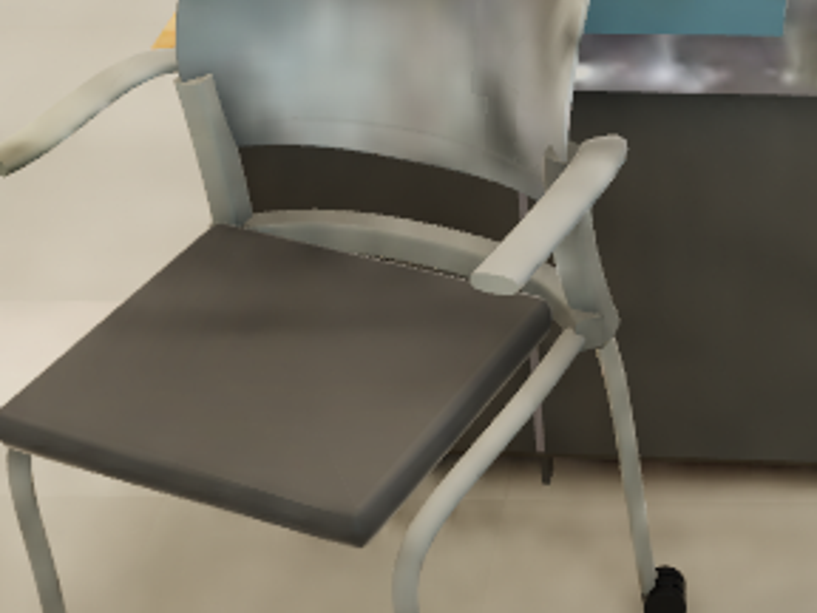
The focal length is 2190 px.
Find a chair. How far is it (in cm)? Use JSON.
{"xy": [290, 29], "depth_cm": 216.9}
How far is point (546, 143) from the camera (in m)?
2.031
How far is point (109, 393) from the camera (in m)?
1.987
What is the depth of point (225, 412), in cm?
195.7
